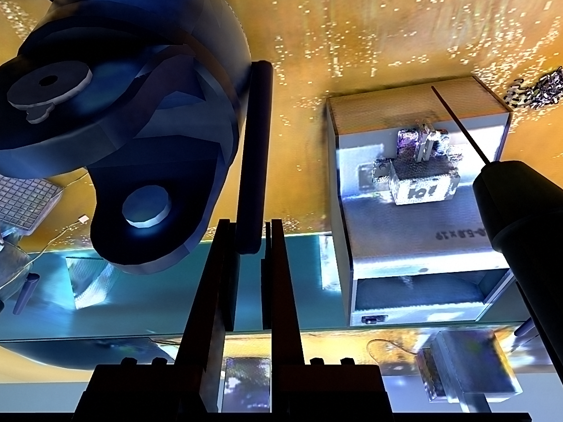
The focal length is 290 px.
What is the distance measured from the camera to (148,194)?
0.507 ft

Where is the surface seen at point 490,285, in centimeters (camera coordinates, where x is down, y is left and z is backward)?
(6.6, -18.3, -26.7)

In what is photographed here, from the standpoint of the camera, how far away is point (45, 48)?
112 mm

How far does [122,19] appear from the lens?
10.7cm

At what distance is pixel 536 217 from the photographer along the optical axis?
0.383 feet

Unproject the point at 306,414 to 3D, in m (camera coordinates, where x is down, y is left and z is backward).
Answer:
(0.046, -0.005, -0.067)

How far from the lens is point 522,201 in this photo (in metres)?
0.12

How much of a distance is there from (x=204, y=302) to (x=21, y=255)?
370 mm

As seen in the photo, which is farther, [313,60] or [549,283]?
[313,60]

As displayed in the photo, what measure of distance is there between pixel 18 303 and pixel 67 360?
0.52m

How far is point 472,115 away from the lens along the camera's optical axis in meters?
0.22

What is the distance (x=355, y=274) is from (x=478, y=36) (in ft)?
0.69

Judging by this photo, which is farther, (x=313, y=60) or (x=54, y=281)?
(x=54, y=281)

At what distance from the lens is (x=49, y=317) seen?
0.64 metres

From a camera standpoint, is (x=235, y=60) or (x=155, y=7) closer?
(x=155, y=7)

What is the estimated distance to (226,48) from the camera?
14.4cm

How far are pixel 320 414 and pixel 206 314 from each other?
0.04m

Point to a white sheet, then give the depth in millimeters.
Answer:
[91,272], 483 millimeters
